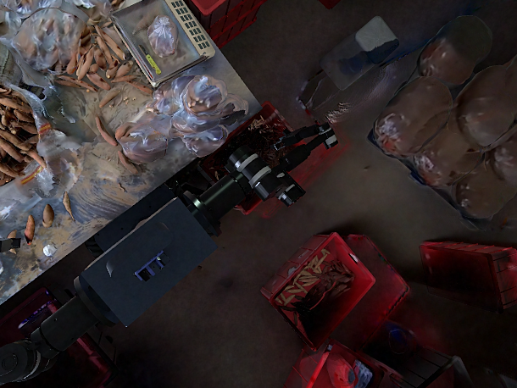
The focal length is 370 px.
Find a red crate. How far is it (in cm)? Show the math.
Location: (318, 322)
Opposite edges: (285, 321), (353, 252)
Size in pixels = √((353 − 285)² + (321 − 252)²) = 97 px
Actual size ≈ 60.6 cm
Depth = focal length × actual size / size in pixels = 370 × 60.6 / 97 = 231.2 cm
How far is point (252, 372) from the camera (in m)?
2.376
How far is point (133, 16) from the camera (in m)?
1.531
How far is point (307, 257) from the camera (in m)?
2.336
